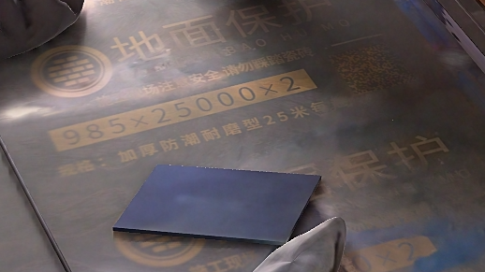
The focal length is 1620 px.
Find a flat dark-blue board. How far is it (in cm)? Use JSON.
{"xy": [189, 205], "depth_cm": 303.5}
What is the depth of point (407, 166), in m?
3.108
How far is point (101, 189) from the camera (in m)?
3.095
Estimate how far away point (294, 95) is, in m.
3.294
